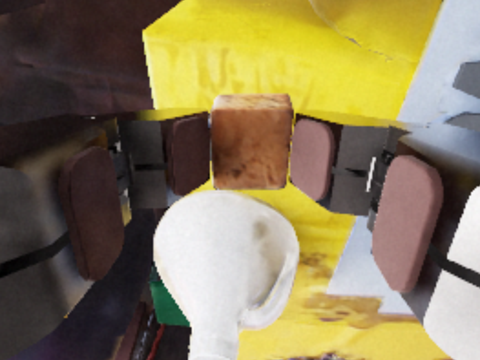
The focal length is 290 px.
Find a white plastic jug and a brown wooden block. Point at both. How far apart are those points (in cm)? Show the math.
White plastic jug: pixel (223, 282), depth ≈ 26.9 cm
Brown wooden block: pixel (240, 145), depth ≈ 13.7 cm
Offset across the image ≈ 9.7 cm
Depth offset = 26.9 - 13.7 = 13.2 cm
Distance = √(offset across the image² + depth offset²) = √(9.7² + 13.2²) = 16.4 cm
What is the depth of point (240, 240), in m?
0.27
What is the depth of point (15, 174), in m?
0.05
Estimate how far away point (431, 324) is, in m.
0.06
